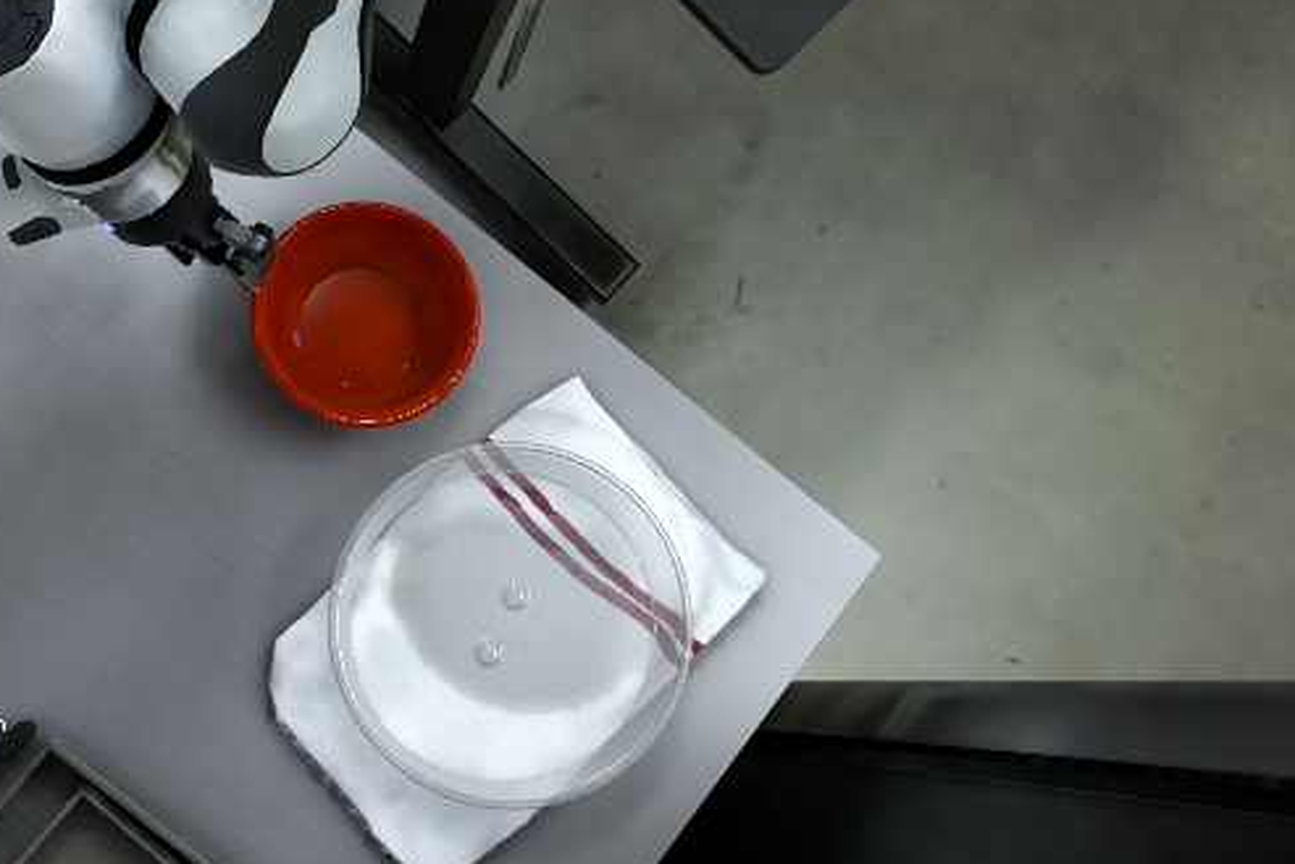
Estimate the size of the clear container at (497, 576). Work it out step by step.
Physical size ≈ 25.6 cm
Edges: (510, 441), (510, 808)
Apparent size = 808 - 441 = 367 px
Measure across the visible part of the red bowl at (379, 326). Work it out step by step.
Physical size ≈ 16.3 cm
Edges: (315, 417), (416, 215)
Apparent size = √((416 - 315)² + (417 - 215)²) = 226 px
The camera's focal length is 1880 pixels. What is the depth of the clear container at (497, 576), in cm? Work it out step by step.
Depth = focal length × physical size / apparent size = 1880 × 25.6 / 367 = 131.1 cm
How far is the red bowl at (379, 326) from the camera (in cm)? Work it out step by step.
Depth = focal length × physical size / apparent size = 1880 × 16.3 / 226 = 135.6 cm
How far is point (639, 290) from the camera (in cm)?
238.3
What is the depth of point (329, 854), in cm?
132.8
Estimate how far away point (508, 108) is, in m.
2.392
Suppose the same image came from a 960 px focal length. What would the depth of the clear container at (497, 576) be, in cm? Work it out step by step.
Depth = focal length × physical size / apparent size = 960 × 25.6 / 367 = 67.0 cm
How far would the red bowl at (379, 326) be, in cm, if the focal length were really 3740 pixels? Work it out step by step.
Depth = focal length × physical size / apparent size = 3740 × 16.3 / 226 = 269.7 cm
